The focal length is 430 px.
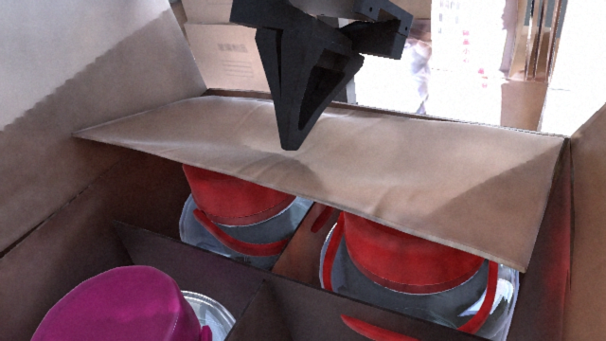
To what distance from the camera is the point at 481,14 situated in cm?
139.4

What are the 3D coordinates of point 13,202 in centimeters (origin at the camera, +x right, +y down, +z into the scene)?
(-22.1, 2.4, 32.6)

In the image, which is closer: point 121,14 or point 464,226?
point 464,226

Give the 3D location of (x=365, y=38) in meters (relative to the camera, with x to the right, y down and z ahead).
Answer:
(0.040, -0.084, 0.271)

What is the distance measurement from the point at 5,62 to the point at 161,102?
0.473 feet

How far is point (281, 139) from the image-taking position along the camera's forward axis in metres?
0.286

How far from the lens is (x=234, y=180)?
360 mm

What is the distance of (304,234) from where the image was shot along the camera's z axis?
361 mm

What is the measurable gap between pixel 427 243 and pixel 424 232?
0.053 m

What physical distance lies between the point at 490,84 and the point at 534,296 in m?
1.337

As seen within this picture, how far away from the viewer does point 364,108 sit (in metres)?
0.398

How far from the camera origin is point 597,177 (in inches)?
9.95

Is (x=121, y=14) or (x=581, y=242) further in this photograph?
(x=121, y=14)

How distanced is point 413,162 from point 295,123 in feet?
0.295

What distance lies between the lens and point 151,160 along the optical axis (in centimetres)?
42.9

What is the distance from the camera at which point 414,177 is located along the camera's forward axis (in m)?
0.276

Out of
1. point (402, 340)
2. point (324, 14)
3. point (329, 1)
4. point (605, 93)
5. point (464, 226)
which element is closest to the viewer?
point (464, 226)
